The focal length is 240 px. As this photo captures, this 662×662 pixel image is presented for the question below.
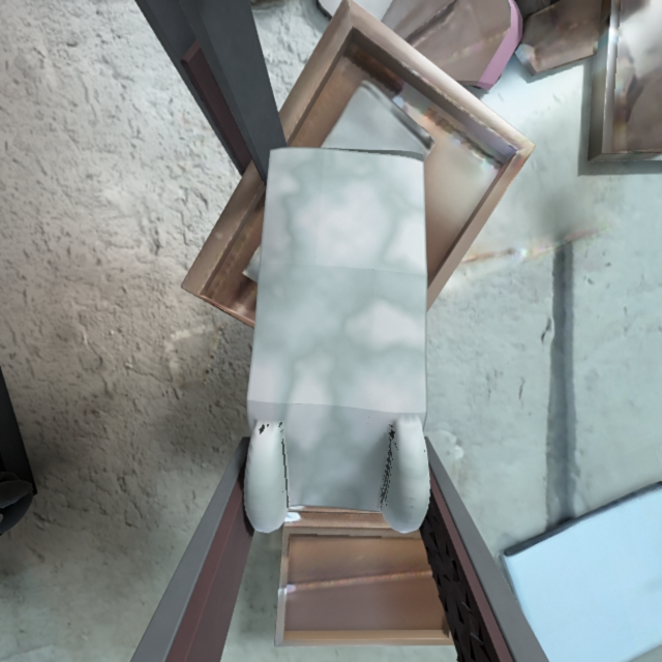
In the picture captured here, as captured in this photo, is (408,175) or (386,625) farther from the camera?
(386,625)

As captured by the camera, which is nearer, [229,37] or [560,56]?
[229,37]

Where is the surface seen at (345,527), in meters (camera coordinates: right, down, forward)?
(0.014, 0.185, 0.228)

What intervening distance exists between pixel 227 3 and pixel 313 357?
0.357 ft

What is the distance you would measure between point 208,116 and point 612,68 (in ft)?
1.416

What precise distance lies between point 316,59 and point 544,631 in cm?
66.4

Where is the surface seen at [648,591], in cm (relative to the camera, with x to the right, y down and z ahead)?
(43.8, 35.9, 33.4)

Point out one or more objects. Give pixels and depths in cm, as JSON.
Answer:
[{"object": "pale grey-green rectangular slab", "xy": [324, 237], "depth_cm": 7.1}]

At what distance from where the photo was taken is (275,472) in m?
0.061

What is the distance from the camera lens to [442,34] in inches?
9.66

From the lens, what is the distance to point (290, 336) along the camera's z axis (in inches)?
2.69

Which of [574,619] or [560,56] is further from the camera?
[574,619]

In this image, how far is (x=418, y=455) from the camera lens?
60mm

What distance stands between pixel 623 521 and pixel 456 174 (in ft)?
1.635

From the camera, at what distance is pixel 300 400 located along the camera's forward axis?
0.067 meters

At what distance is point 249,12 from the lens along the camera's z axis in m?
0.079

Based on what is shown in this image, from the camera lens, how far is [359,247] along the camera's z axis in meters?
0.071

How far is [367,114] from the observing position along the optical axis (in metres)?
0.129
